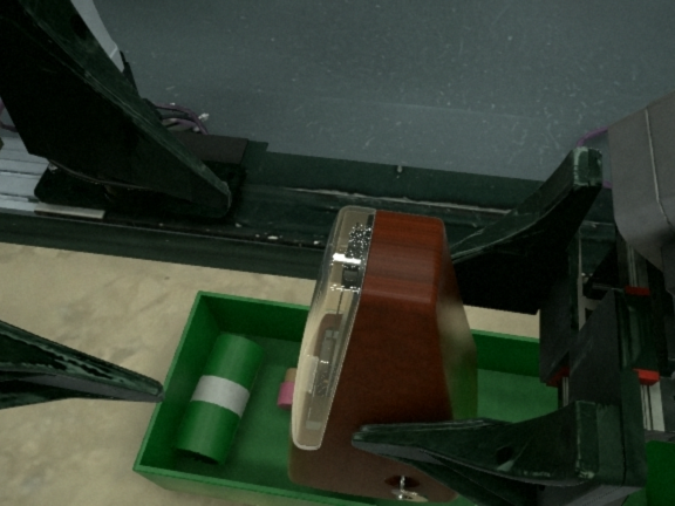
Given the tin @ <213, 415> and the point at <665, 84>, return the one farther from the camera.
point at <665, 84>

For this image, determine the depth of the point at <618, 117>. (in cm) Digits only.
61.3

What's the range from the camera to the point at <177, 72>? (in cm) Digits only.
68.8

